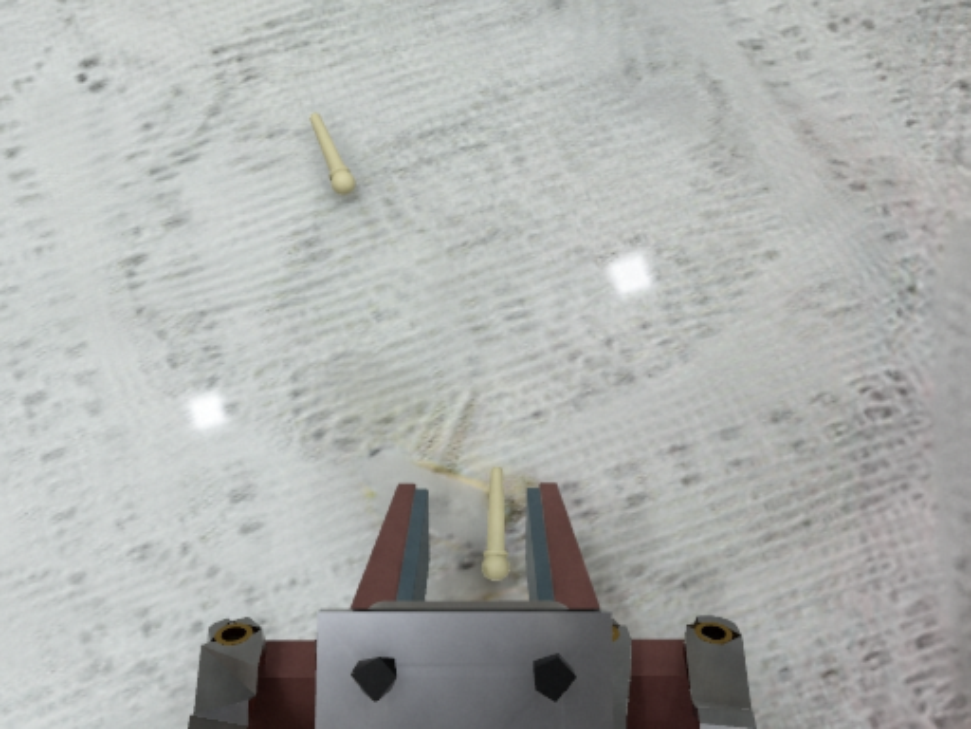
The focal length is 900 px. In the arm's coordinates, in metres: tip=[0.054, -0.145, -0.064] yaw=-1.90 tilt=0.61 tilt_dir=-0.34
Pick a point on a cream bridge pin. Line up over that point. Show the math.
Cream bridge pin: at (494, 560)
Going straight down, the gripper lands at: (477, 540)
Gap right in the image: about 0.004 m
Gap up in the image: about -0.006 m
Image right, in the arm's axes = (cos(yaw), sin(yaw)) = (cos(-1.90), sin(-1.90)) = (-0.323, -0.946)
Image up, in the arm's axes = (-sin(yaw), cos(yaw)) = (0.946, -0.323)
Move = gap right * image right + gap up * image up = 0.004 * (-0.323, -0.946) + (-0.006) * (0.946, -0.323) = (-0.007, -0.002) m
Goal = tip + move = (0.054, -0.145) + (-0.007, -0.002) = (0.047, -0.147) m
Length of the move = sqrt((-0.007)^2 + (-0.002)^2) = 0.007 m
Lined up before moving (within 0.02 m)? 0.007 < 0.02, so yes
